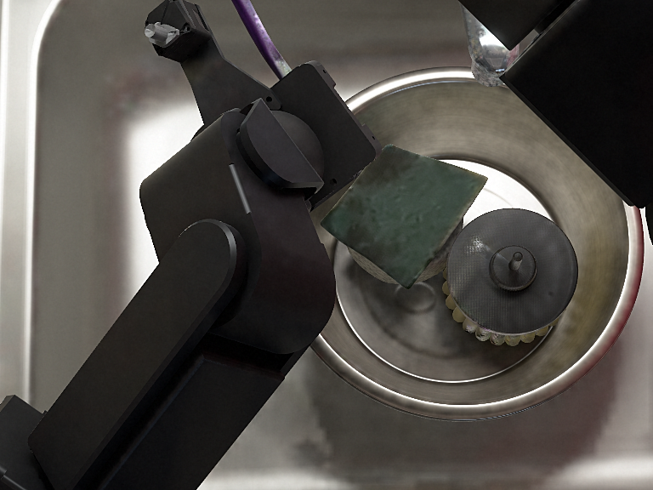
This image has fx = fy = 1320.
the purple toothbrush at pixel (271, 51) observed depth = 81.5 cm
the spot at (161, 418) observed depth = 60.8 cm
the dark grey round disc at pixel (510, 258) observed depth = 92.2 cm
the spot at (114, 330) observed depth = 62.3 cm
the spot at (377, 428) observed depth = 94.7 cm
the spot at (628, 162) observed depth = 51.5 cm
